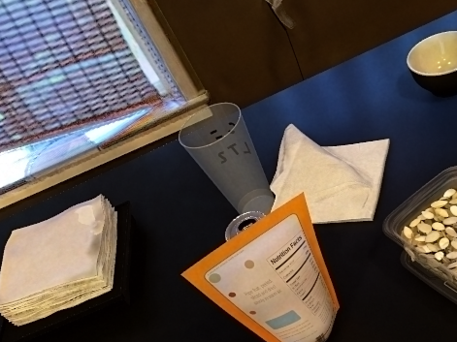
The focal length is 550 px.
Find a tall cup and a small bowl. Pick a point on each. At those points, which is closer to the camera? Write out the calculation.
Tall cup: pixel (211, 139), depth: about 80.5 cm
Small bowl: pixel (454, 51), depth: about 89.7 cm
Depths: 80.5 < 89.7
Closer: tall cup
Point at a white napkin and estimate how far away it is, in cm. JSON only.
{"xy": [350, 174], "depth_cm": 81.1}
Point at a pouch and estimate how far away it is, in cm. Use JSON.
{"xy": [291, 307], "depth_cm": 60.3}
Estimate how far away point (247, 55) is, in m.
1.638
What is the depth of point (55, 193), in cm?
180.7
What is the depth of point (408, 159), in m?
0.822
